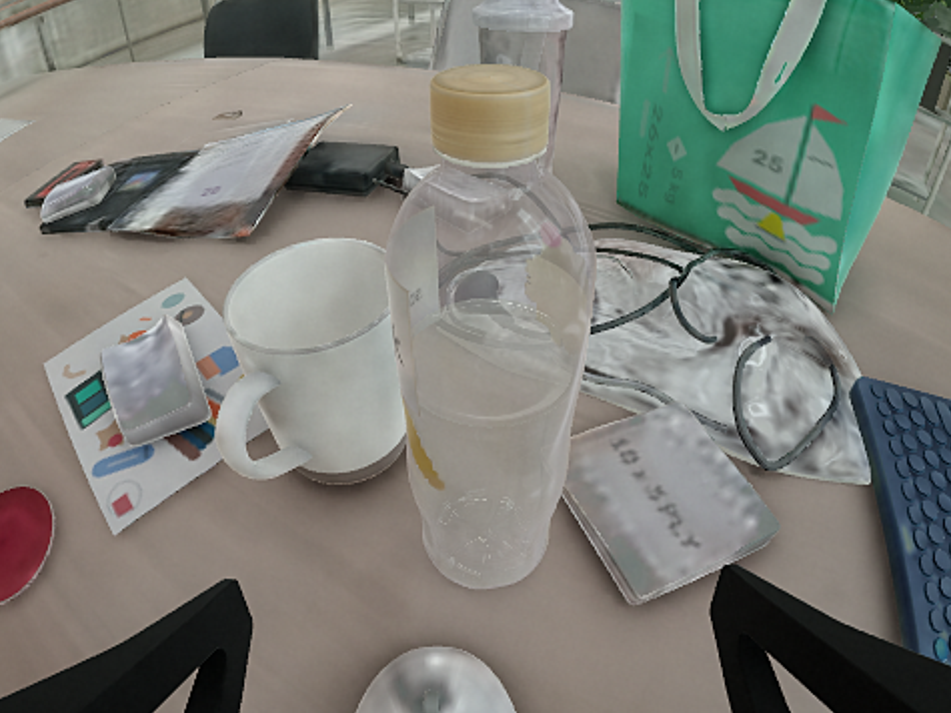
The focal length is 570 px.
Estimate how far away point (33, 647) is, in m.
0.227
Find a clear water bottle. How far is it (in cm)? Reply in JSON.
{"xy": [467, 383], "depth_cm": 15.5}
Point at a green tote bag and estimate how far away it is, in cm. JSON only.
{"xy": [789, 89], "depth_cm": 34.2}
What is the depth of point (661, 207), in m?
0.478
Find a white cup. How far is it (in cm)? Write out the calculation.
Pixel: (307, 327)
Opposite edges: (310, 240), (310, 478)
Size in the image = 478 - 240 = 238 px
Real size ≈ 12.8 cm
Distance from the camera = focal length × real size / size in the image = 570 × 12.8 / 238 = 30.7 cm
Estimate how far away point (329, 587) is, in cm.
26.7
